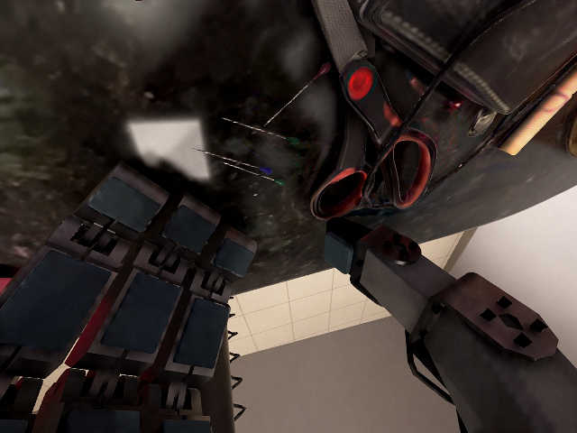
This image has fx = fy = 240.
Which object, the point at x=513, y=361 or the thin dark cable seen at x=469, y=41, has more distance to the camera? the thin dark cable seen at x=469, y=41
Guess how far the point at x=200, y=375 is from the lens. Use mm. around 117 mm
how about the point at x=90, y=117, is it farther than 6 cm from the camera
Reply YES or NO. YES
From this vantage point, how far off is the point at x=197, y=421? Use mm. around 101 mm
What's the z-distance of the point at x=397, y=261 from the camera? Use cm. around 10.6 cm
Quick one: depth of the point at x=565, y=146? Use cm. around 20.3 cm
